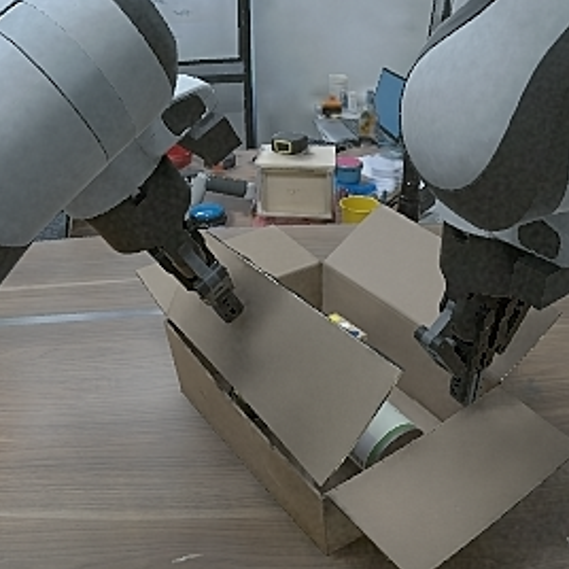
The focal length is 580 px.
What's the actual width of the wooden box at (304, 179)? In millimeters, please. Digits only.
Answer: 144
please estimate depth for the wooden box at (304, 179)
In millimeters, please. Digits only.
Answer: 1065
